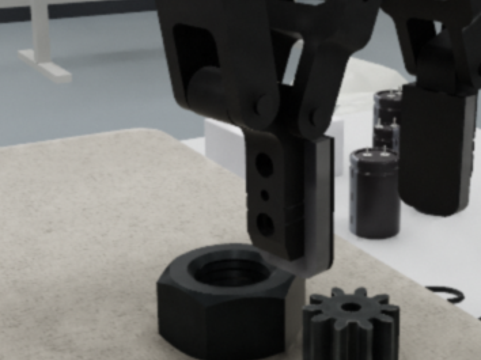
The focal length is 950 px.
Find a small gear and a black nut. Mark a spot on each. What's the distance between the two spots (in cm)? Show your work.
Small gear: pixel (351, 337), depth ≈ 28.9 cm
Black nut: pixel (214, 307), depth ≈ 30.7 cm
Difference across the image ≈ 4.3 cm
Depth difference = 30.7 − 28.9 = 1.8 cm
Total distance = √(difference across the image² + depth difference²) = √(4.3² + 1.8²) = 4.7 cm
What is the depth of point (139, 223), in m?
0.436
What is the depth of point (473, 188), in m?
0.623
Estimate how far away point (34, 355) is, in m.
0.320
